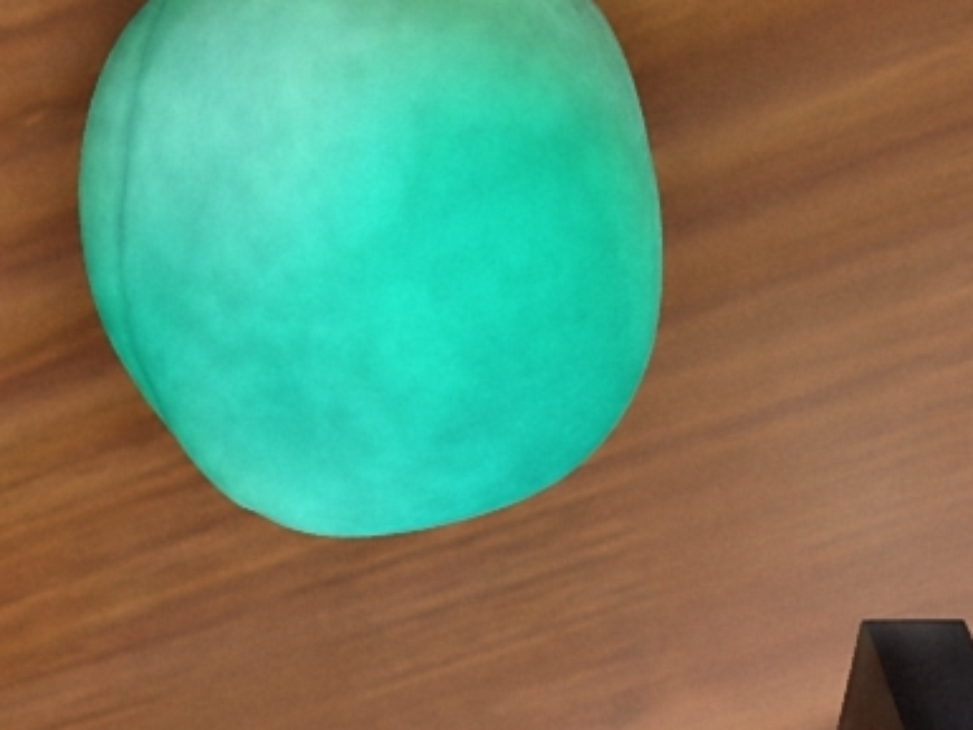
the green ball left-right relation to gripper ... right
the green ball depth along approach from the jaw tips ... 4cm
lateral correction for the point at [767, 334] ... right
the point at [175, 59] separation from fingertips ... 6cm
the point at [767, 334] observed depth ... 23cm
